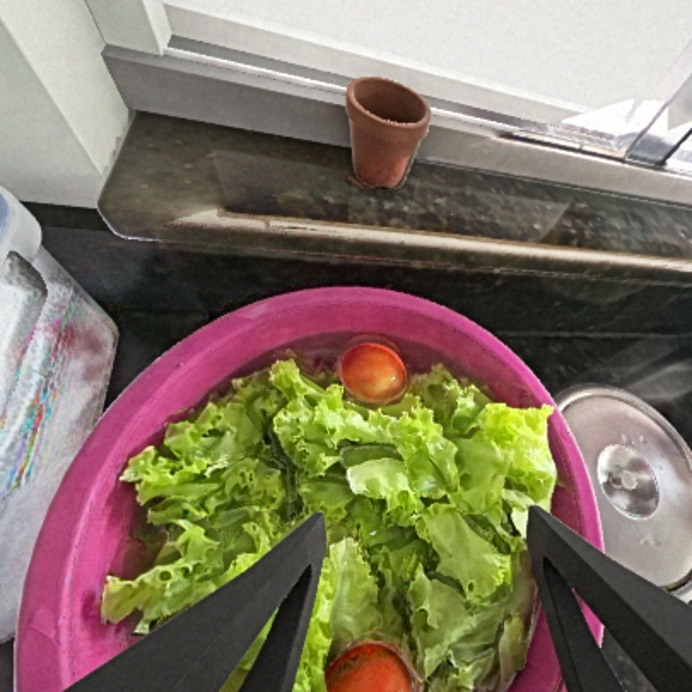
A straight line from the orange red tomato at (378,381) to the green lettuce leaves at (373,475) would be 0.069 m long.
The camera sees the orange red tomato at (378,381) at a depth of 0.237 m.
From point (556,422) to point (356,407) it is 0.153 m.
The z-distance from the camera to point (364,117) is 0.204 m.
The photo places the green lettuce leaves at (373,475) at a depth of 0.195 m.
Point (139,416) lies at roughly 0.210 m from the camera.
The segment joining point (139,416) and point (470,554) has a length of 0.208 m.
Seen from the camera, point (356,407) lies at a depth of 0.240 m.
